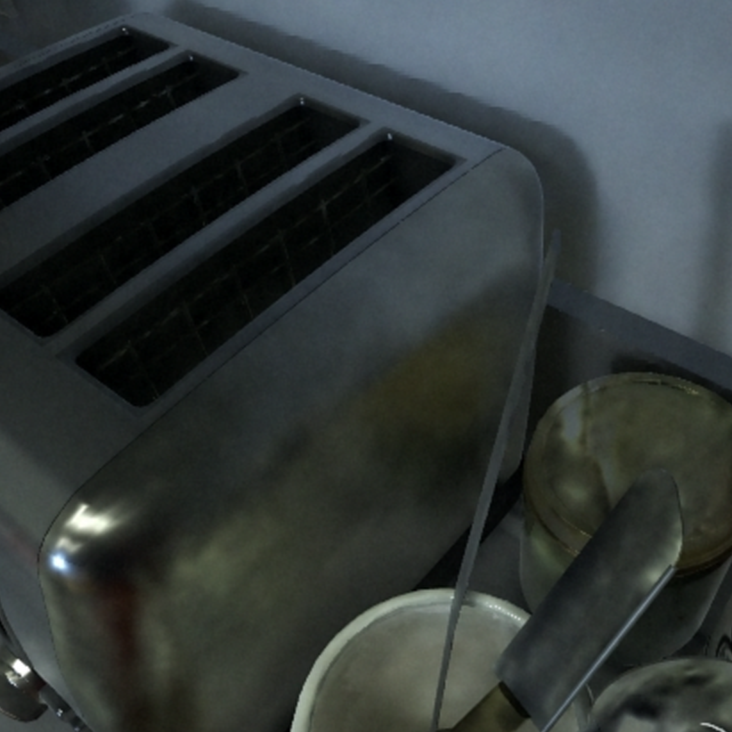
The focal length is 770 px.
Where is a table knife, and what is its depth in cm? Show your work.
Position in the image: (597, 620)
Edge pixels: (528, 618), (597, 671)
Size in pixels = √((597 - 528)² + (671 - 618)²) = 87 px
Actual size ≈ 2.7 cm
Depth = focal length × actual size / size in pixels = 770 × 2.7 / 87 = 23.9 cm
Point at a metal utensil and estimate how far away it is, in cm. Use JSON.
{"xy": [462, 581], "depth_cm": 23.6}
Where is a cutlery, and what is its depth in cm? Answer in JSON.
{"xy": [620, 718], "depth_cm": 21.7}
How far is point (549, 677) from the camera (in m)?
0.232
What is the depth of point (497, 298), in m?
0.283
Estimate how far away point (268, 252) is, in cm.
28.3
